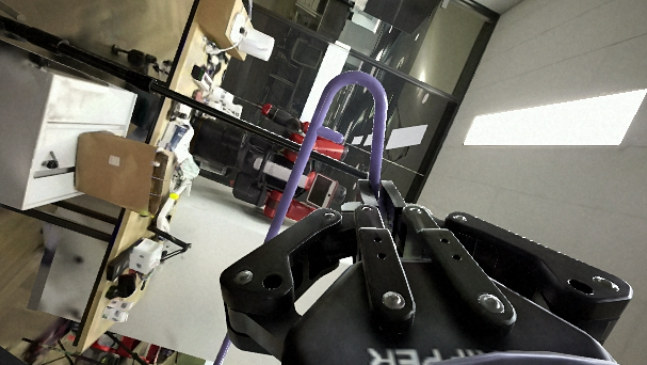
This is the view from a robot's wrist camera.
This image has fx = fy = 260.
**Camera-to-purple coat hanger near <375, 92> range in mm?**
about 142 millimeters

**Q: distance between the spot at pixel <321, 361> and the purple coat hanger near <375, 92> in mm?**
about 124 millimeters

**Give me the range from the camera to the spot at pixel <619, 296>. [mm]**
about 79 millimeters

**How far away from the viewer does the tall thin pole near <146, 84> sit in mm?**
about 539 millimeters

